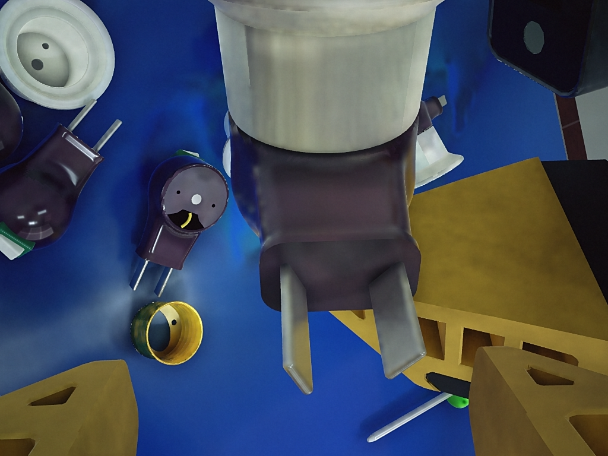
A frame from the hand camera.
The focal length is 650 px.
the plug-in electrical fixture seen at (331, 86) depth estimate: 94 millimetres
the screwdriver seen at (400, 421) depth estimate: 406 millimetres
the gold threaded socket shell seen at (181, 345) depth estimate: 318 millimetres
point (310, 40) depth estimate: 89 millimetres
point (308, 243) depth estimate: 88 millimetres
